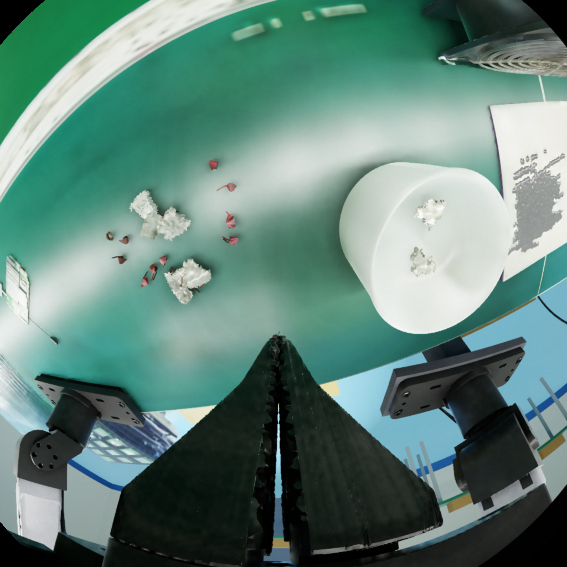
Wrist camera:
Question: The surface at (135,169) nearer to the lens than the white cup located at (388,200)?
Answer: No.

Question: What's the range from the camera to the circuit board located at (14,280)? Report lengths in inches. No need to be exact. Reply in plain English.
Answer: In camera coordinates, the circuit board located at (14,280) has a depth of 7 inches.

Question: What's the range from the camera to the surface at (324,283)? Report lengths in inches. No need to be exact. Reply in plain English.
Answer: The camera is separated from the surface at (324,283) by 7 inches.

Question: quick check: the surface at (298,409) or the surface at (57,248) closer to cam? Reply in plain English.
Answer: Weighing the surface at (298,409) against the surface at (57,248) for camera distance, the nearer is the surface at (298,409).

Question: Which one is closer to the lens, the surface at (123,383) or the surface at (462,184), in this image? Reply in plain English.
Answer: Of the surface at (123,383) and the surface at (462,184), nearest the camera position is the surface at (462,184).

Question: what depth is the surface at (47,435) at
Report lengths in inches. No need to be exact. Reply in plain English.
Answer: The surface at (47,435) appears at a camera distance of 6 inches.

Question: dist the surface at (123,383) to the surface at (47,435)? Report lengths in inches. No need to be exact. Reply in plain English.
Answer: Going straight from the surface at (123,383) to the surface at (47,435) covers 5 inches.

